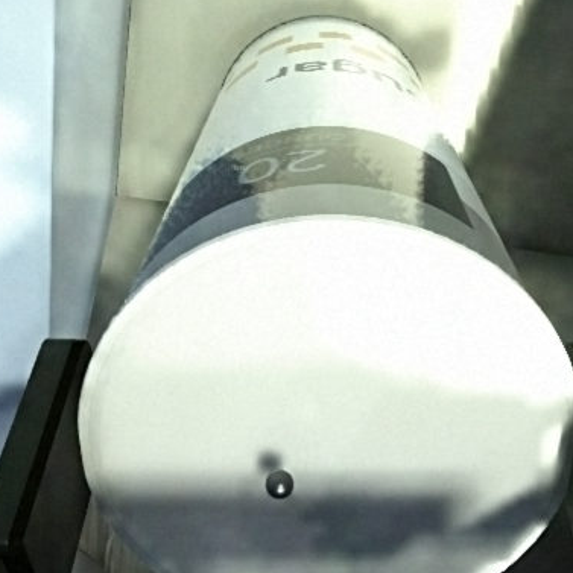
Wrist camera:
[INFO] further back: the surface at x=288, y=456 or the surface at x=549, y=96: the surface at x=549, y=96
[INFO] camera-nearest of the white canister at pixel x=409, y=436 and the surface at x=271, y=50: the white canister at pixel x=409, y=436
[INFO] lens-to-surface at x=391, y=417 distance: 4.6 inches
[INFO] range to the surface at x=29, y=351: 6.8 inches
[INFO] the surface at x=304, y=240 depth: 4.2 inches
